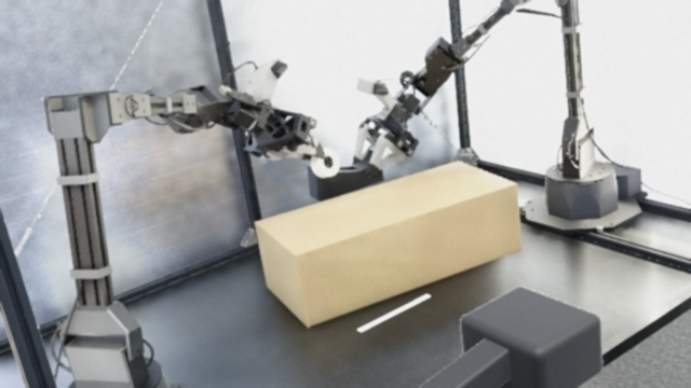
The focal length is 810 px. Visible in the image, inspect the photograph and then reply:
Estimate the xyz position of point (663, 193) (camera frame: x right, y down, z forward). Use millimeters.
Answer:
(586, -1, 1485)

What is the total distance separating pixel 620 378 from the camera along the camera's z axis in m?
2.28

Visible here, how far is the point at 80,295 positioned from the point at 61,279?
46.9 centimetres

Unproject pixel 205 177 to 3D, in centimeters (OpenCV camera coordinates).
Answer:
(-26.9, -3.2, 154.8)

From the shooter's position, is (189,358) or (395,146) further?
(395,146)

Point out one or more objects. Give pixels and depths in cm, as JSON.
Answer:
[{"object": "tan box", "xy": [365, 244], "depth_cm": 129.8}, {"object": "white tape roll", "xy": [333, 164], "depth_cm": 143.1}]

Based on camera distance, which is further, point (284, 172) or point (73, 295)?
point (284, 172)

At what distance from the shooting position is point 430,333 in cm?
122.2

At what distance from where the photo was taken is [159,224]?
4.957 ft

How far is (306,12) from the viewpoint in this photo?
1.61m

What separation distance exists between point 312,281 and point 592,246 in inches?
20.20

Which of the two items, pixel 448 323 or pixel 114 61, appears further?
pixel 114 61

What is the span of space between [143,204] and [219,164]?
0.17 metres

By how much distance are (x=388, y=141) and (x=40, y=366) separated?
1.01 metres

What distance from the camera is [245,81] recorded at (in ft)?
5.11

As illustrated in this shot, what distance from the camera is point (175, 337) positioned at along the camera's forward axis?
1.32m

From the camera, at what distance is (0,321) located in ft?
4.50

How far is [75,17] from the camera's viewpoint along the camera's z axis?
134.4 cm
